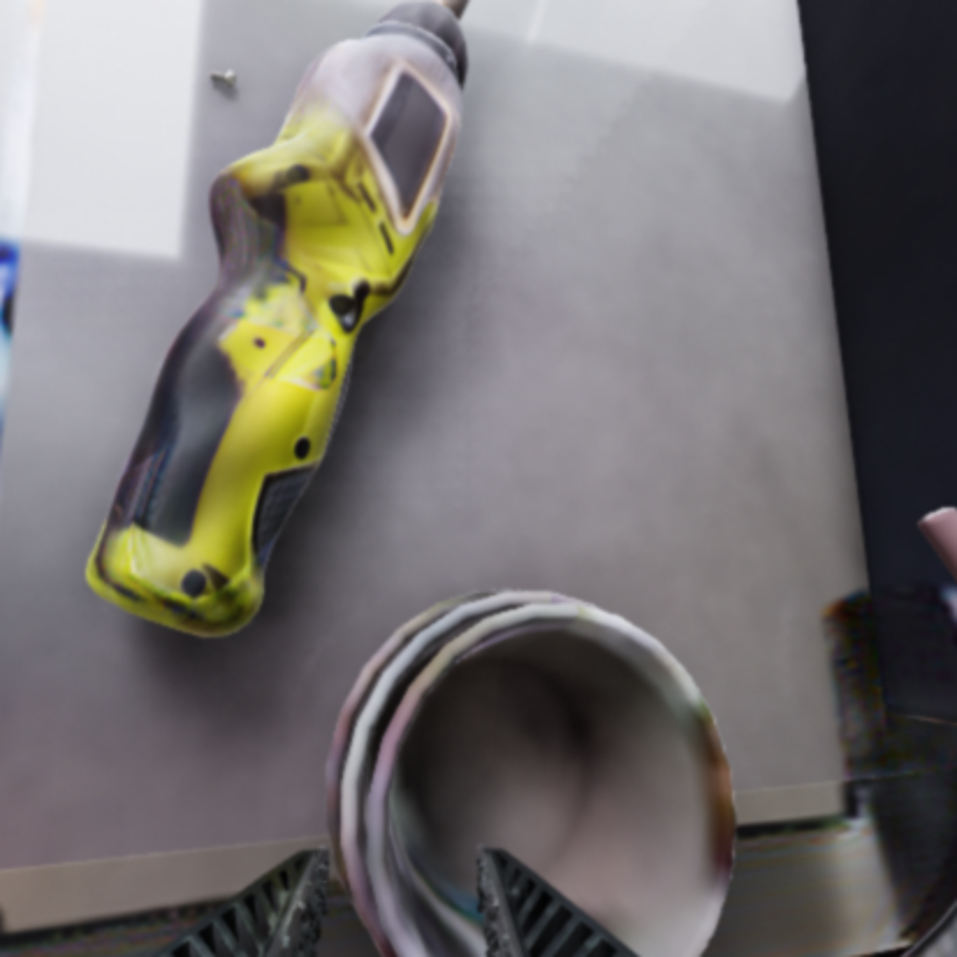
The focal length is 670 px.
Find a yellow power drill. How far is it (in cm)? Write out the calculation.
Pixel: (327, 239)
Endpoints: (208, 198), (402, 286)
Apparent span = sqrt((402 - 208)^2 + (286 - 198)^2) = 213 px
Actual span ≈ 5.9 cm
Distance from the camera = focal length * actual span / apparent span = 670 * 5.9 / 213 = 18.6 cm
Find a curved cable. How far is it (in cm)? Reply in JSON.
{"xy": [946, 531], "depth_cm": 19.0}
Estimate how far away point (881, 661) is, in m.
0.260
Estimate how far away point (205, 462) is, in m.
0.165
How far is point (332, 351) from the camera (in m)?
0.189
